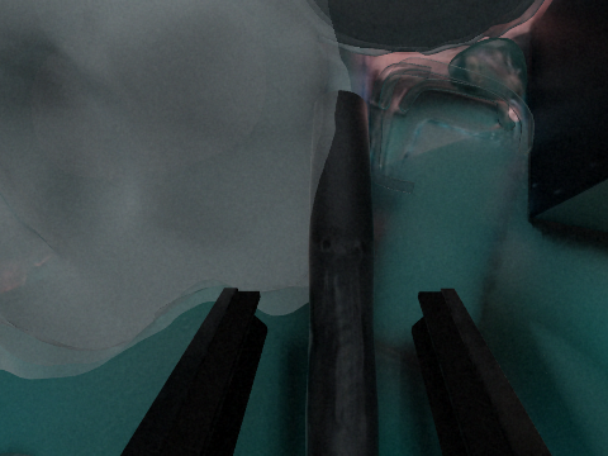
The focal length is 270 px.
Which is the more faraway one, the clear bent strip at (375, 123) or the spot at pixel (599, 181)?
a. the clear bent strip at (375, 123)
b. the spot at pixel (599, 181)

a

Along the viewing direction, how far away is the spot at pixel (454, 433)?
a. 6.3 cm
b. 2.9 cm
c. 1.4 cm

a

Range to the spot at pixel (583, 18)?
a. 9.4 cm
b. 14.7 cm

b

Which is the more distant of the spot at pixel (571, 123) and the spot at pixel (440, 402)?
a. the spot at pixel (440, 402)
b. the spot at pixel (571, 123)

b

